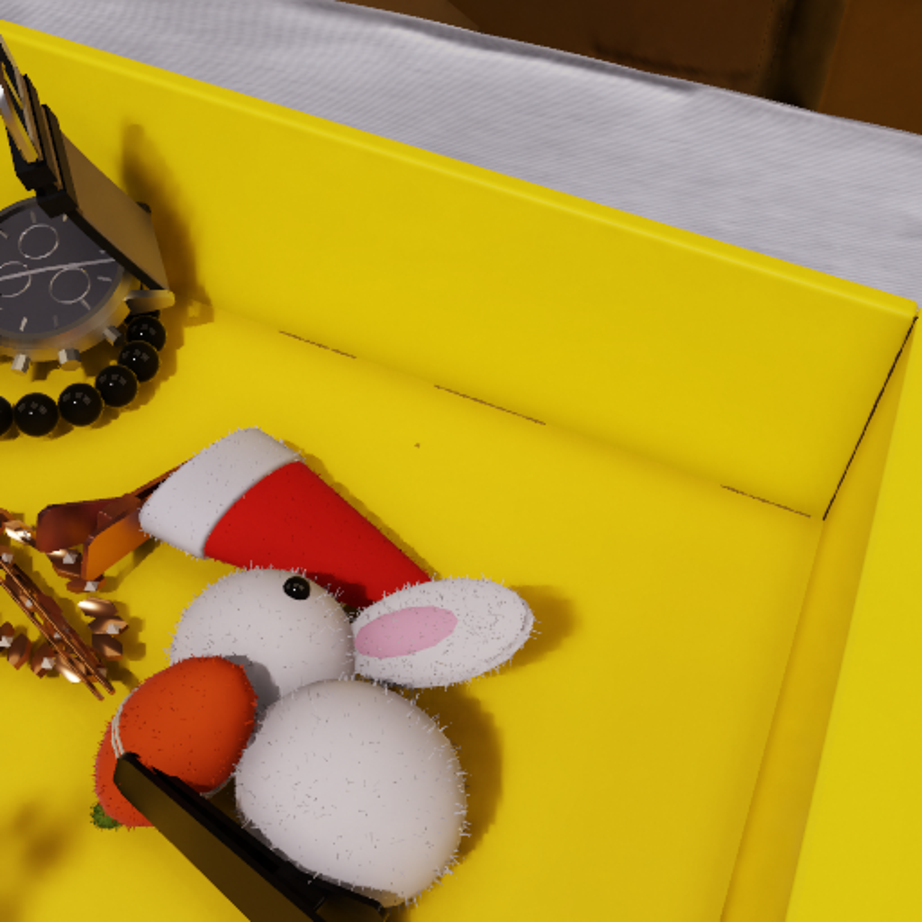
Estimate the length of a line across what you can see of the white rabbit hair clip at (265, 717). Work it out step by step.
Physical span ≈ 5.0 cm
Edge pixels: (140, 680), (466, 778)
Span in the image = sqrt((466 - 140)^2 + (778 - 680)^2) = 340 px
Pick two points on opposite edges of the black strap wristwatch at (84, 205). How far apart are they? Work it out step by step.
Physical span ≈ 3.1 cm
Edge pixels: (7, 205), (149, 205)
Span in the image = 149 - 7 = 142 px
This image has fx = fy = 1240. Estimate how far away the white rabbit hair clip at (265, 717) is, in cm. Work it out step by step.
Distance from the camera = focal length * physical span / span in the image = 1240 * 5.0 / 340 = 18.2 cm
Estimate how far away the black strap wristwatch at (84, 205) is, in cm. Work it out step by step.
Distance from the camera = focal length * physical span / span in the image = 1240 * 3.1 / 142 = 27.1 cm
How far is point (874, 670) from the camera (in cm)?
16.7
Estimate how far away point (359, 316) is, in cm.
27.9
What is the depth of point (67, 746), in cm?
20.7
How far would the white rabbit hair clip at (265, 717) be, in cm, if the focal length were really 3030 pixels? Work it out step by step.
Distance from the camera = focal length * physical span / span in the image = 3030 * 5.0 / 340 = 44.6 cm
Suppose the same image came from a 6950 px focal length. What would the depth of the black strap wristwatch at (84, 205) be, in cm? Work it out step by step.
Distance from the camera = focal length * physical span / span in the image = 6950 * 3.1 / 142 = 151.7 cm
